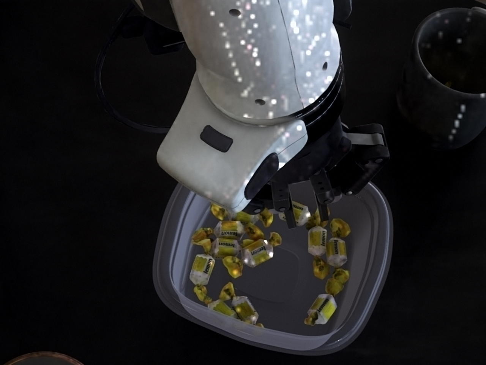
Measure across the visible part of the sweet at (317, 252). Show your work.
Real size ≈ 5.0 cm
Opposite edges: (315, 220), (320, 279)
Size in the image = √((320 - 315)² + (279 - 220)²) = 59 px
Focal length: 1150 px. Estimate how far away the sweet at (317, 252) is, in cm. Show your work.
Distance = focal length × real size / size in the image = 1150 × 5.0 / 59 = 97.5 cm
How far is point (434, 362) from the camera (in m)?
0.903
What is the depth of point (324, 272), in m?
0.927
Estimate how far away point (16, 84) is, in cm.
99.8
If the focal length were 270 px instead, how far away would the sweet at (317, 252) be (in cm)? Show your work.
Distance = focal length × real size / size in the image = 270 × 5.0 / 59 = 22.9 cm
